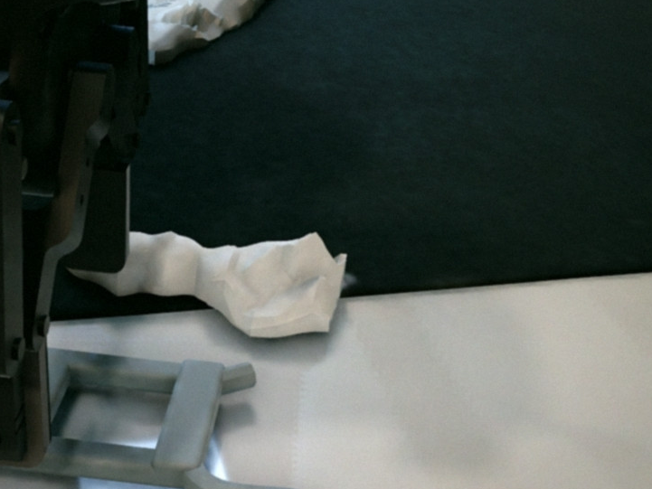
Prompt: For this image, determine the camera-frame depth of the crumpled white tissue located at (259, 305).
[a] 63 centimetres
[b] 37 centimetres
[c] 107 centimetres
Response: [b]

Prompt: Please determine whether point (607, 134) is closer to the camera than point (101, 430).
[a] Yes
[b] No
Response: [b]

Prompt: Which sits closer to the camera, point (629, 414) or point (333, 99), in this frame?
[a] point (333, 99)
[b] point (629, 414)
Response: [b]

